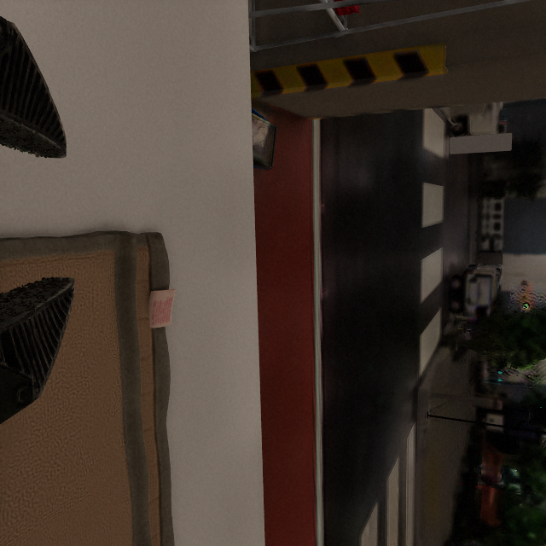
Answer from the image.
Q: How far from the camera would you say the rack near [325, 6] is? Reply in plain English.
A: Close to 1.617 m.
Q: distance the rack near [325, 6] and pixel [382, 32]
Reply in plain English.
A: Somewhere around 0.381 m.
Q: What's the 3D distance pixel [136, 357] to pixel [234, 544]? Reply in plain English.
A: I get 0.282 m.
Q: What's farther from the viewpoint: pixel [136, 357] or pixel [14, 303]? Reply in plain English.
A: Pixel [136, 357].
